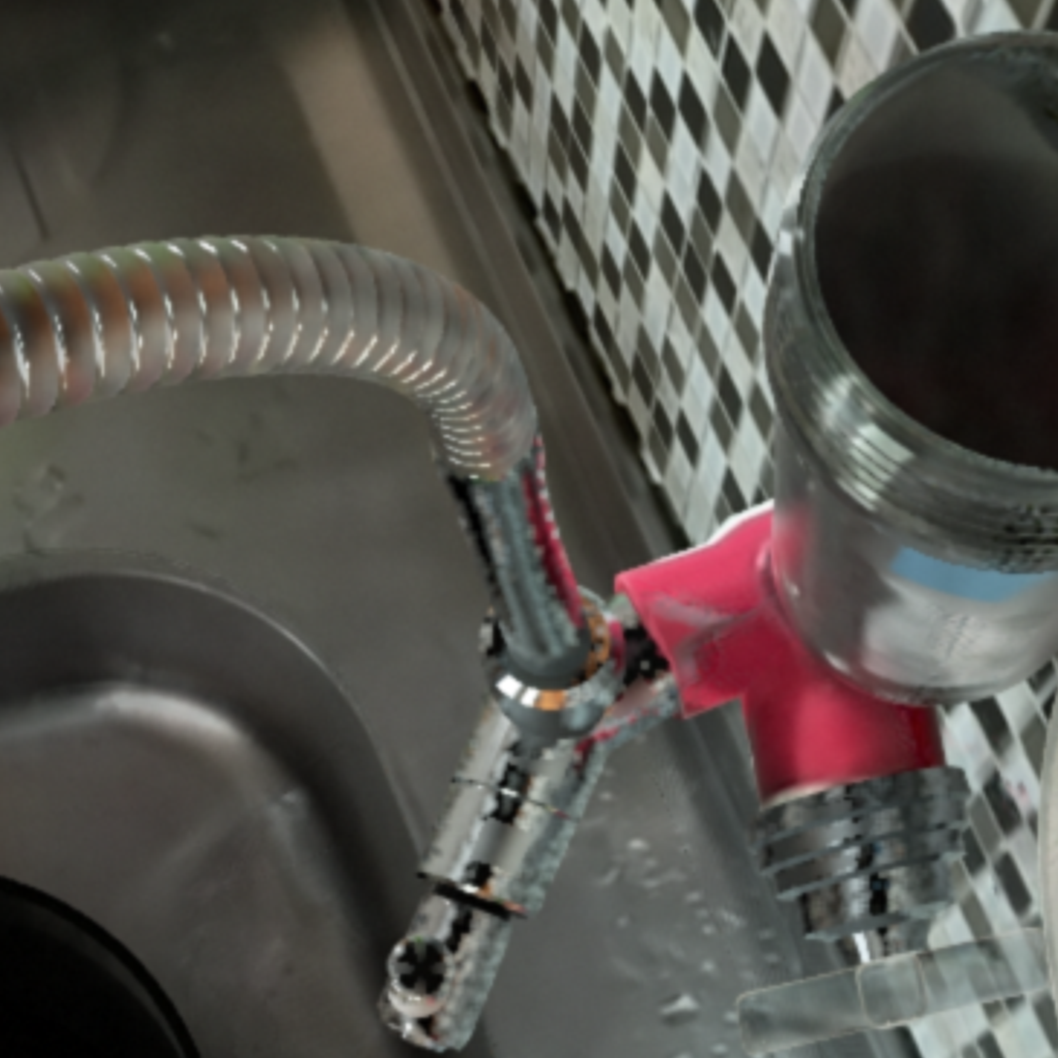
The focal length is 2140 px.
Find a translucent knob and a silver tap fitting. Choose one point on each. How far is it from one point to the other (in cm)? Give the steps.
Translucent knob: at (914, 984), depth ≈ 35.6 cm
Silver tap fitting: at (433, 963), depth ≈ 34.9 cm
Gap across the image ≈ 8.0 cm
Depth gap = 35.6 − 34.9 = 0.7 cm
Total distance = √(gap across the image² + depth gap²) = √(8.0² + 0.7²) = 8.0 cm
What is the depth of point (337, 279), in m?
0.232
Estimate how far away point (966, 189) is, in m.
0.323
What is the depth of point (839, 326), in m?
0.346
